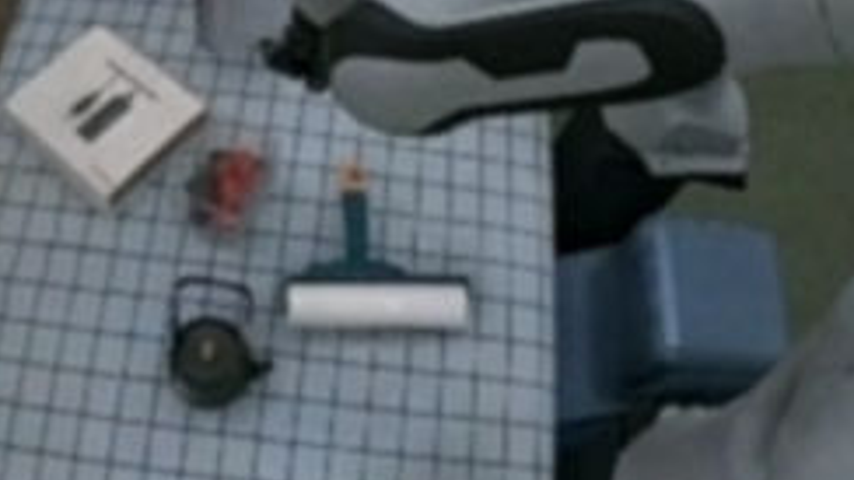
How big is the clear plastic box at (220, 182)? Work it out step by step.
Actual size: about 13.2 cm
Opposite edges: (196, 232), (249, 126)
Apparent size = sqrt((249 - 196)^2 + (232 - 126)^2) = 119 px
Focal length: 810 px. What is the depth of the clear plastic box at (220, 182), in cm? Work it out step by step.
Depth = focal length * actual size / apparent size = 810 * 13.2 / 119 = 89.8 cm
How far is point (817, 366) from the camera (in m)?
0.54
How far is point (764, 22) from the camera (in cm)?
32.1
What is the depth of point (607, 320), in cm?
105.0
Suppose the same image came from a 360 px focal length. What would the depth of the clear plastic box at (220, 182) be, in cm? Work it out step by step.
Depth = focal length * actual size / apparent size = 360 * 13.2 / 119 = 39.9 cm
